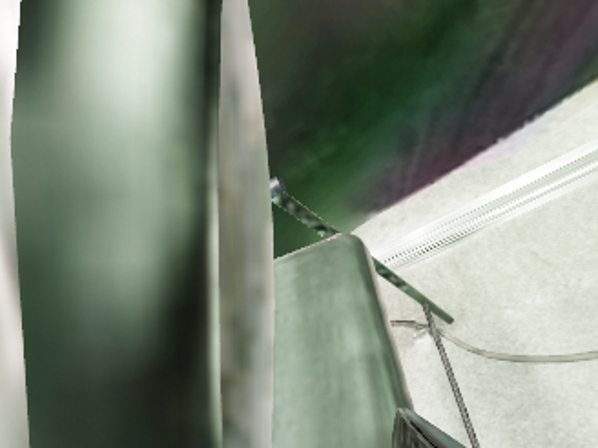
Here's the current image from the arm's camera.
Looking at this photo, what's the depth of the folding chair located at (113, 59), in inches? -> 1.1 inches
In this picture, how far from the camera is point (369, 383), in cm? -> 34.5 centimetres
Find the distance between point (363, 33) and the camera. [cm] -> 64.9 centimetres
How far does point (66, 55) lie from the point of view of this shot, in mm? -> 26 millimetres
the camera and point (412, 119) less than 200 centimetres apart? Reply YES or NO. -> YES
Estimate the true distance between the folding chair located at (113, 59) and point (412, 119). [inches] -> 31.2 inches
